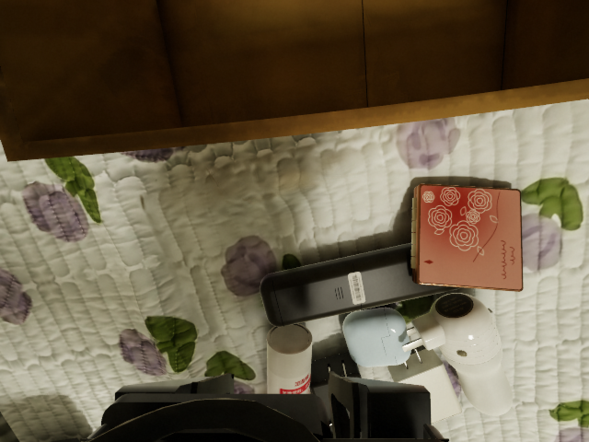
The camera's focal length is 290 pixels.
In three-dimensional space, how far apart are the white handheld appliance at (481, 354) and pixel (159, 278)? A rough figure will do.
Straight line: 0.24 meters.
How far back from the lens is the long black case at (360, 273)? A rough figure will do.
0.21 meters.
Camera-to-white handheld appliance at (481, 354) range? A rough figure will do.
It's roughly 0.20 meters from the lens.
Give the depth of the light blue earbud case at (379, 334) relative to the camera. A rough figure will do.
0.23 meters or so.
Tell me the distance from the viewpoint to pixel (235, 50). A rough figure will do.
The camera is 0.18 meters from pixel (235, 50).
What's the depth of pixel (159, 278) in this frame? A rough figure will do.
It's 0.21 meters away.
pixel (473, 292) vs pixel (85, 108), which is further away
Pixel (473, 292), I'd say.
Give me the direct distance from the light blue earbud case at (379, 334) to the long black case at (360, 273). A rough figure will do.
Best guess: 0.06 meters.
